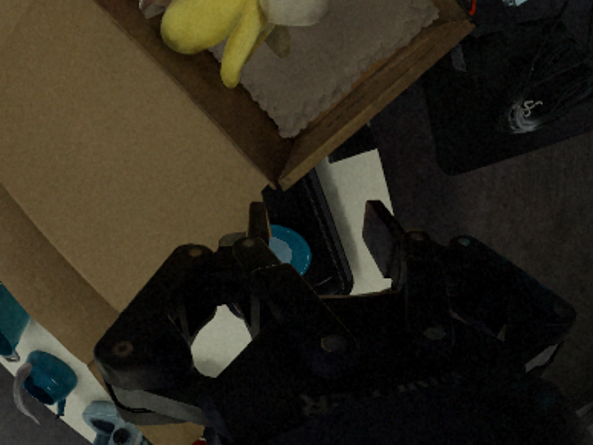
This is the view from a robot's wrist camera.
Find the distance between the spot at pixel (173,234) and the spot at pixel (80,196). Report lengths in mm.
75 mm
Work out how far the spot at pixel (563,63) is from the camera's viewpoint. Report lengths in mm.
338 mm
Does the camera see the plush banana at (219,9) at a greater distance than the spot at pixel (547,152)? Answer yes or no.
no
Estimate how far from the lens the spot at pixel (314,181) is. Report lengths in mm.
335 mm
